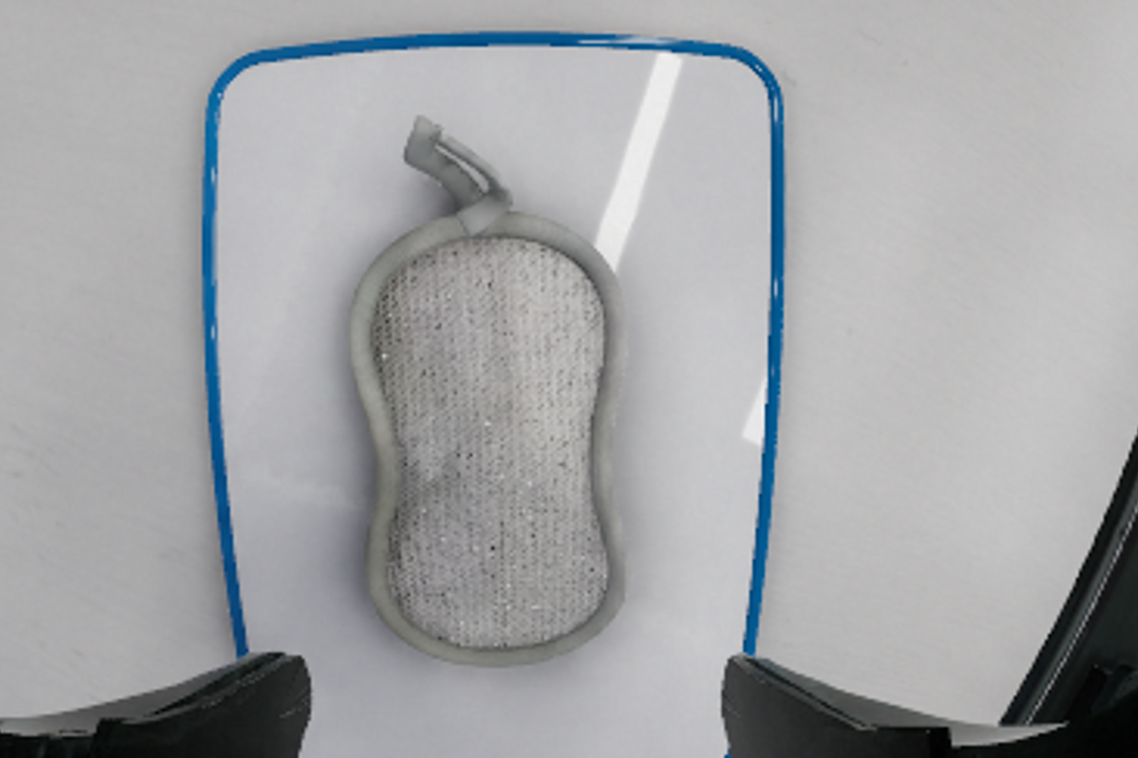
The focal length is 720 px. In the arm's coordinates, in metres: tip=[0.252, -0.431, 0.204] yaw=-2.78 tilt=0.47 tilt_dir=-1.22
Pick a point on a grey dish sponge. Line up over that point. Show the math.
Grey dish sponge: pixel (520, 476)
Where the gripper would land: (517, 485)
Gap right in the picture ≈ 0.001 m
Gap up in the picture ≈ 0.003 m
Picture right, in the arm's axes = (cos(yaw), sin(yaw)) = (cos(-2.78), sin(-2.78)) = (-0.935, -0.354)
Picture up, in the arm's axes = (-sin(yaw), cos(yaw)) = (0.354, -0.935)
Move = gap right × picture right + gap up × picture up = 0.001 × (-0.935, -0.354) + 0.003 × (0.354, -0.935) = (0.000, -0.003) m
New position = tip + move = (0.252, -0.431) + (0.000, -0.003) = (0.252, -0.434) m
Distance to move = √(0.000² + (-0.003)²) = 0.003 m
Lined up already (within 0.02 m)? 0.003 < 0.02, so yes
